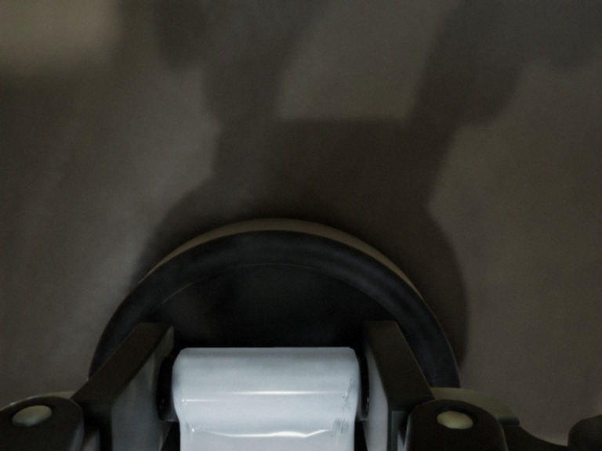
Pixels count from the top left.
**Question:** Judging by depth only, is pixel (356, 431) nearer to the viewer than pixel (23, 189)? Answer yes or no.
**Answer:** yes

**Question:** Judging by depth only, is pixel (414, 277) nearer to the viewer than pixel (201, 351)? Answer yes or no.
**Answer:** no

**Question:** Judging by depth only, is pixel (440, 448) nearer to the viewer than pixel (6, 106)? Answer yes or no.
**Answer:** yes

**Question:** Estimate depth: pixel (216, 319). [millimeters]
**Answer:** The camera is 115 millimeters from pixel (216, 319).

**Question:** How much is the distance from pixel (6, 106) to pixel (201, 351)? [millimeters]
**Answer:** Close to 87 millimeters.

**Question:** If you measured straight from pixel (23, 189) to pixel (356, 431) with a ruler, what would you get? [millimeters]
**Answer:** 105 millimeters

